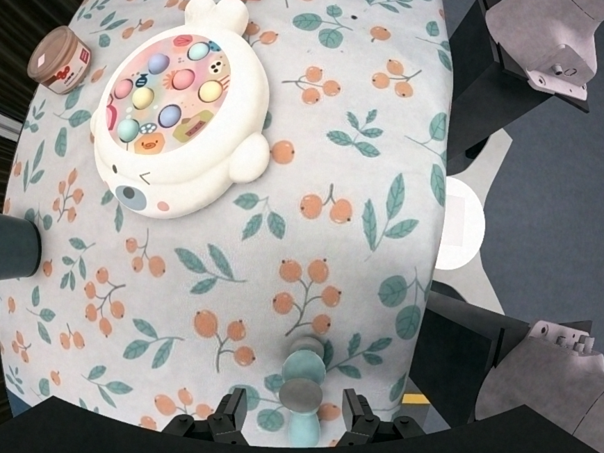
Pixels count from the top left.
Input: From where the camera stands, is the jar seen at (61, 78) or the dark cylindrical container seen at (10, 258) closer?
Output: dark cylindrical container
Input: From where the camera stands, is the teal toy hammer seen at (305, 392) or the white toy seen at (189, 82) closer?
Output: teal toy hammer
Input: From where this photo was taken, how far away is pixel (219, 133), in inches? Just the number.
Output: 9.1
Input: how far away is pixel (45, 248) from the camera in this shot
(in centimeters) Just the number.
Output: 27.0
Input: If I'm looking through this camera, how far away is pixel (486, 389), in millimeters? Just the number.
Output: 248
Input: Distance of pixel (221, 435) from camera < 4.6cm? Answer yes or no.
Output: no
